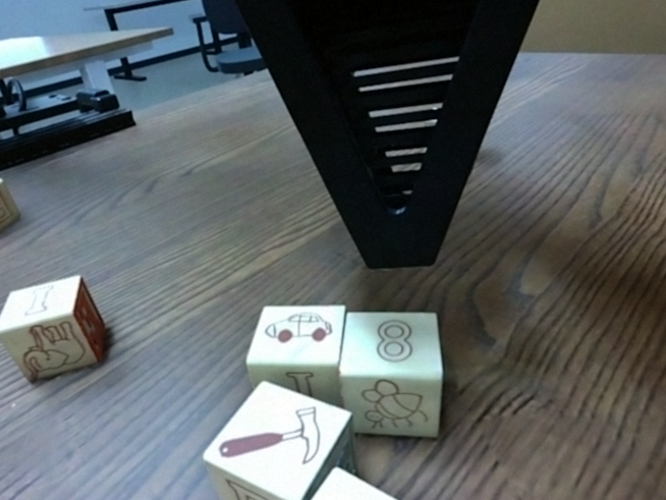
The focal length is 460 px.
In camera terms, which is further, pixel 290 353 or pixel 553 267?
pixel 553 267

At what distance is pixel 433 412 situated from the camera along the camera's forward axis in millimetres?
141

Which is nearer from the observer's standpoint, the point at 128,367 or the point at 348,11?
the point at 348,11

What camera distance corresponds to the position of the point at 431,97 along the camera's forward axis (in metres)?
0.11

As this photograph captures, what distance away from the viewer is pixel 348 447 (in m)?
0.13

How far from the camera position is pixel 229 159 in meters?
0.40

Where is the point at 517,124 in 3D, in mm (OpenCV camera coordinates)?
(150, -101, 402)

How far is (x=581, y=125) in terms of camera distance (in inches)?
15.11

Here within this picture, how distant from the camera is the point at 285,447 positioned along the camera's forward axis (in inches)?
4.53

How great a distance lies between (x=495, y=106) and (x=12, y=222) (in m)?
0.36

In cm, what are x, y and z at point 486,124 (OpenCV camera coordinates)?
(3.2, -2.6, 10.2)

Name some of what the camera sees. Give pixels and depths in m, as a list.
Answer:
- cube (402, 385): 0.136 m

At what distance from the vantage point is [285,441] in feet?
0.38

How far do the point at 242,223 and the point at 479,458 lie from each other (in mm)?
203

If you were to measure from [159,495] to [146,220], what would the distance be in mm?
216

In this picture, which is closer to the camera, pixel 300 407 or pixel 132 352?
pixel 300 407

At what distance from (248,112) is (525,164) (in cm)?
31.8

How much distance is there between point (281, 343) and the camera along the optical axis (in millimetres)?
149
